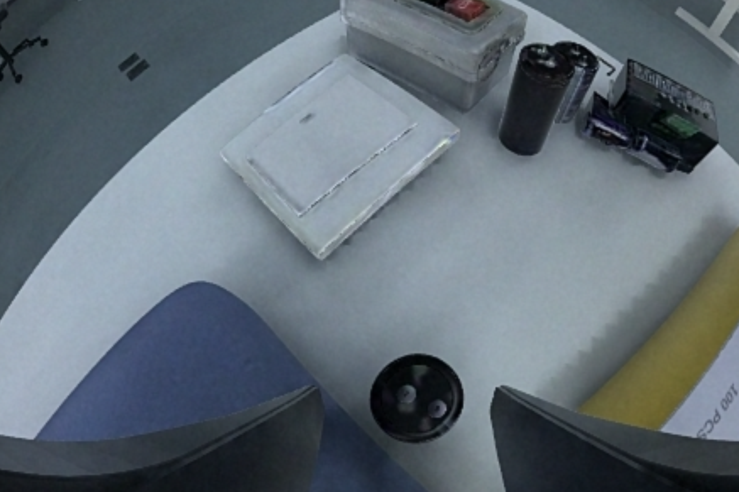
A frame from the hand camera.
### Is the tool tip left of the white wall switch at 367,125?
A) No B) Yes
A) No

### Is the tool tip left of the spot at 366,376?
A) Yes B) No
B) No

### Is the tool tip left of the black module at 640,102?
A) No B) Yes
B) Yes

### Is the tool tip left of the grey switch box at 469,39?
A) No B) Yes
B) Yes

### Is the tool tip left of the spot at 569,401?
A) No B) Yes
B) Yes

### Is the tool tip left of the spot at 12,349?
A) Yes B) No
B) No

